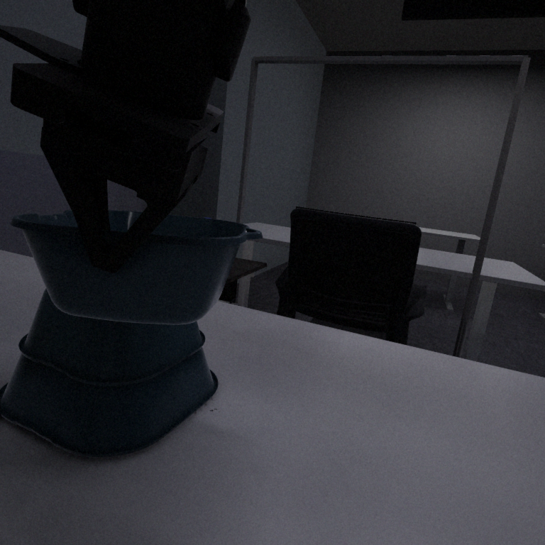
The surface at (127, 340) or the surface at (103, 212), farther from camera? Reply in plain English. It would be the surface at (127, 340).
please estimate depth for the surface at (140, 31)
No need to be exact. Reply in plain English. I'd estimate 14 cm.
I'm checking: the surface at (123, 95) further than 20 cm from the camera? no
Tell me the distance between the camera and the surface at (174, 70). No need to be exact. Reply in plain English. Estimated at 15 cm.
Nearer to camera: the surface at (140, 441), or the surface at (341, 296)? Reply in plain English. Pretty sure it's the surface at (140, 441).
